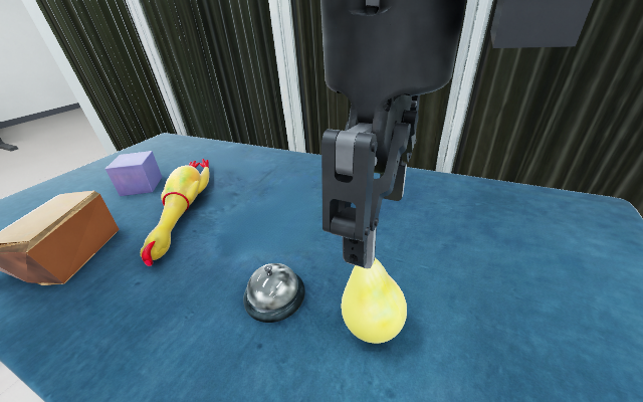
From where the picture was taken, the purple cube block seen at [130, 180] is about 59.1 cm away.
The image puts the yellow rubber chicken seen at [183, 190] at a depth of 52.2 cm.
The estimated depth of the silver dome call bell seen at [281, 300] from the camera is 33.1 cm.
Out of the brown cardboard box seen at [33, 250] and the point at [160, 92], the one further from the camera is the point at [160, 92].
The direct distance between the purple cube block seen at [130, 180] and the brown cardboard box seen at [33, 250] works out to 26.1 cm.
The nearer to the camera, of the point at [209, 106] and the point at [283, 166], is the point at [283, 166].
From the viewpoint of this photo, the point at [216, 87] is 99.0 cm away.
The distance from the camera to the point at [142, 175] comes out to 59.0 cm.
